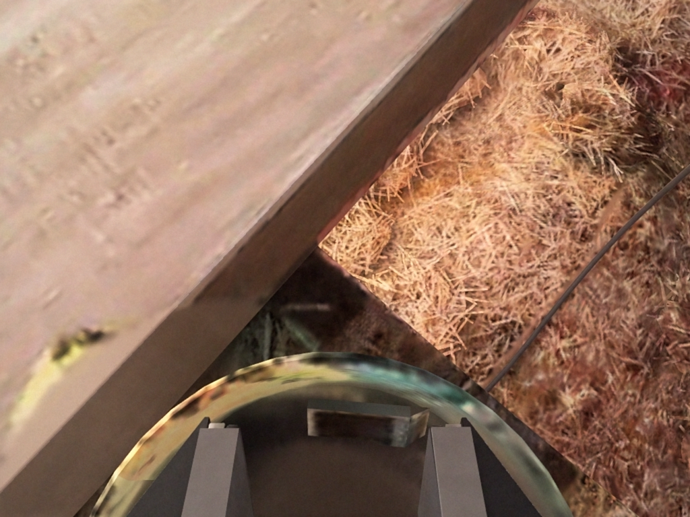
The surface at column 503, row 39 is located 19.4 centimetres from the end effector's fingertips.
From the lens, the surface at column 199, row 244 is about 15.8 centimetres away.
The gap from the gripper tips to the surface at column 406, row 472 is around 4.1 centimetres.
With respect to the gripper tips, the lateral displacement of the surface at column 199, row 244 is 3.4 centimetres left.
